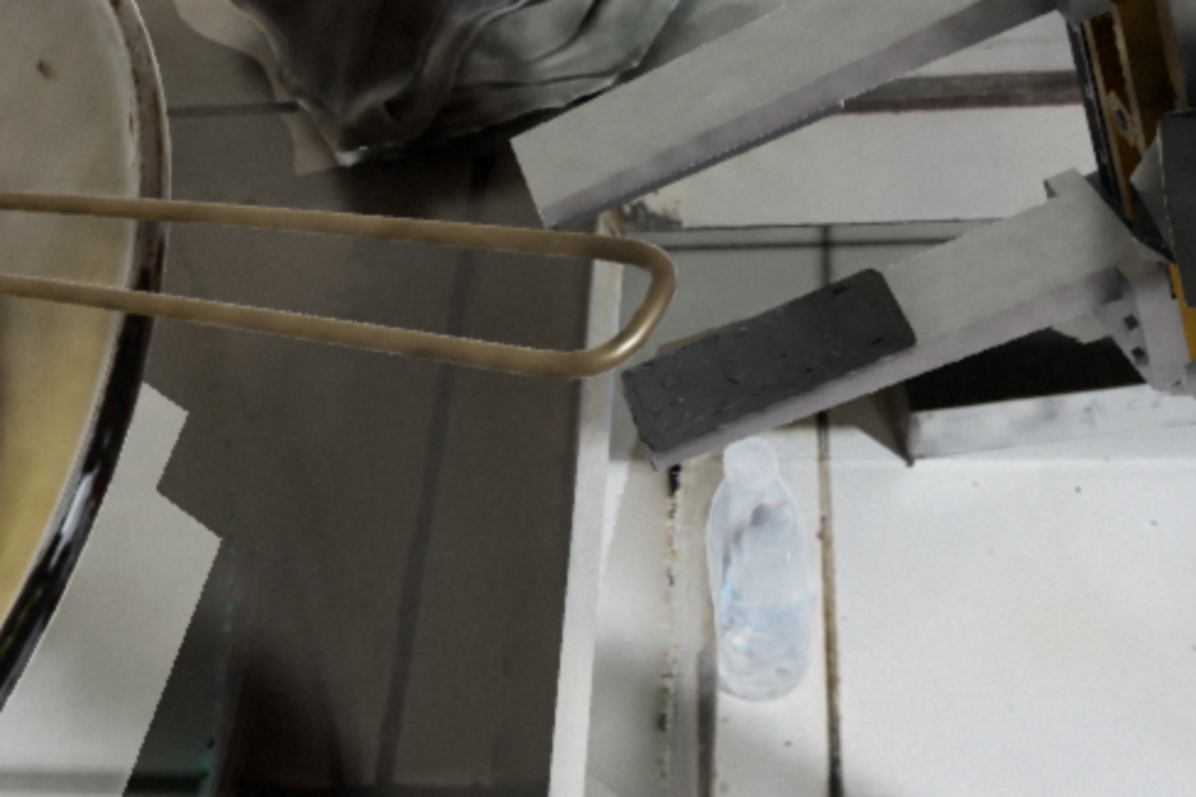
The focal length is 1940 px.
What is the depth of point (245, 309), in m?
0.361
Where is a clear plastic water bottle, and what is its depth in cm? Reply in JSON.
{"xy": [771, 627], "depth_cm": 118.0}
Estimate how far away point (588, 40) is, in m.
0.763
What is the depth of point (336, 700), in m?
0.591
